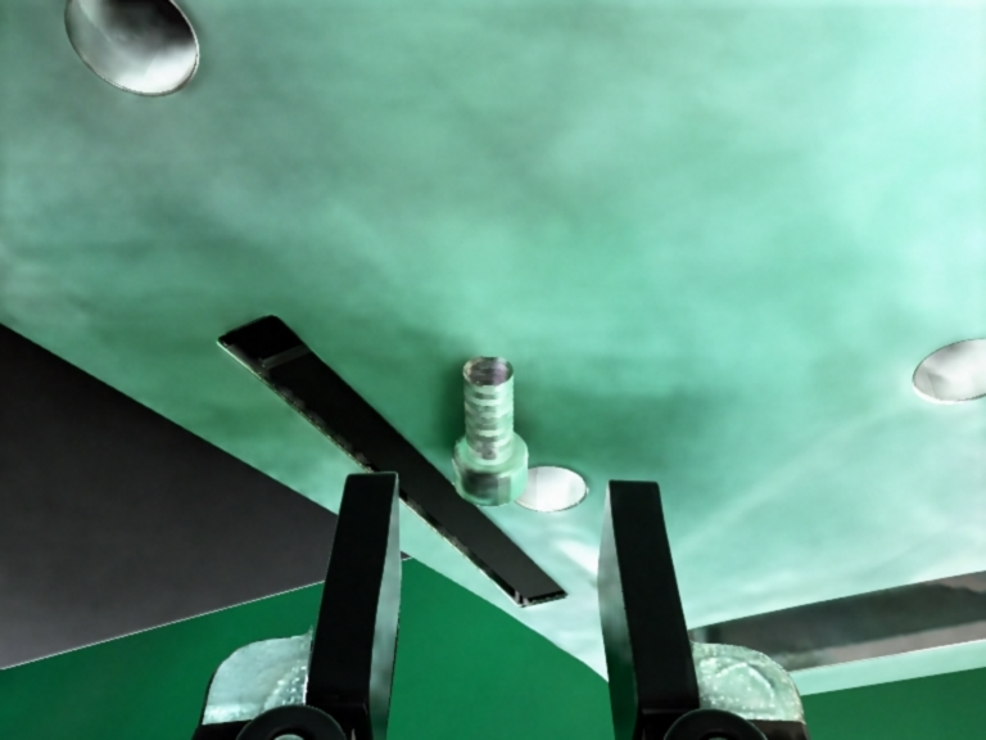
- how far left or right do the fingers have to go to be in line with the bolt located at (487, 395)
Give it in cm.
= left by 0.2
- how far left or right do the fingers have to go to be in line with pixel (638, 55)
Give it in cm.
= right by 1.5
- how far left or right do the fingers have to go to be in line with pixel (858, 649)
Give it in cm.
= right by 8.5
- Quick check: fingertips to the bolt located at (487, 395), along the approach axis, how far in cm? Number only.
= 1.0
- Straight-line distance, gripper fingertips to pixel (514, 93) in cm? Number only.
= 6.2
- Determine the axial distance between the fingertips and pixel (638, 55). Give it in cm. Number only.
= 0.6
